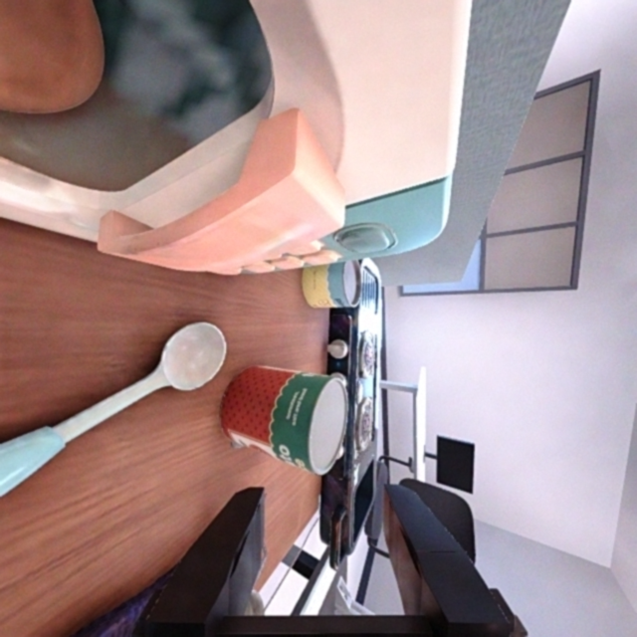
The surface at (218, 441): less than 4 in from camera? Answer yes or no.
No.
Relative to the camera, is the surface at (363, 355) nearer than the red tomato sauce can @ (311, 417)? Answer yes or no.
No.
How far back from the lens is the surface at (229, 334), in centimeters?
17.8
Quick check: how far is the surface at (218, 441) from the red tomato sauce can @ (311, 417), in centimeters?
8.9
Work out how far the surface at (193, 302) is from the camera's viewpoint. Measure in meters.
0.152
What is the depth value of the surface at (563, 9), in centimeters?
9.9
